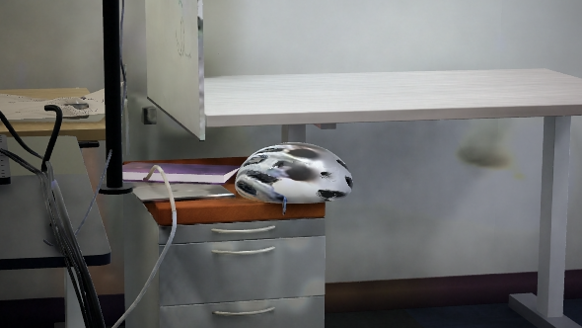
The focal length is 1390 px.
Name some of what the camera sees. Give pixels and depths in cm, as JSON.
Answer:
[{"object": "black cord", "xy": [92, 314], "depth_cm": 190.4}, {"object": "white helmet", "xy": [259, 172], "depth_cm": 311.5}]

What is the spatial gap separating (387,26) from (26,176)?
1823 millimetres

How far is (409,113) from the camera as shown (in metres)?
3.339

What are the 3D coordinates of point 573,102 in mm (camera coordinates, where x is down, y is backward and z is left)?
(-154, -3472, -706)

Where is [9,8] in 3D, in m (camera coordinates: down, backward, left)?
(-0.430, -3.851, 0.780)

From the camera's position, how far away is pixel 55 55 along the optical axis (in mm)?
3902

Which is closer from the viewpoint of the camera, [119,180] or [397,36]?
[119,180]

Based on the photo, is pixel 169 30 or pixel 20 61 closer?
pixel 169 30

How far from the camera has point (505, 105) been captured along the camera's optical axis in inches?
134.36

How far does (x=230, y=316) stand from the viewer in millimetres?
3125

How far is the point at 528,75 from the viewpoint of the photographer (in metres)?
4.019

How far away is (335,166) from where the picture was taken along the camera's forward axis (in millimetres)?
3128

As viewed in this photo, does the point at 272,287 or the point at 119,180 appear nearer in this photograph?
the point at 119,180

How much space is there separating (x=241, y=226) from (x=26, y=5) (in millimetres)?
1145

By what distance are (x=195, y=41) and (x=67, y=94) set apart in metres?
0.660

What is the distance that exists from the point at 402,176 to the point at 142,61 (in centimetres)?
86.0

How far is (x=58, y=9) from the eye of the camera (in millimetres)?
3881

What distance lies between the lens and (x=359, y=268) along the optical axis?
4.213 meters
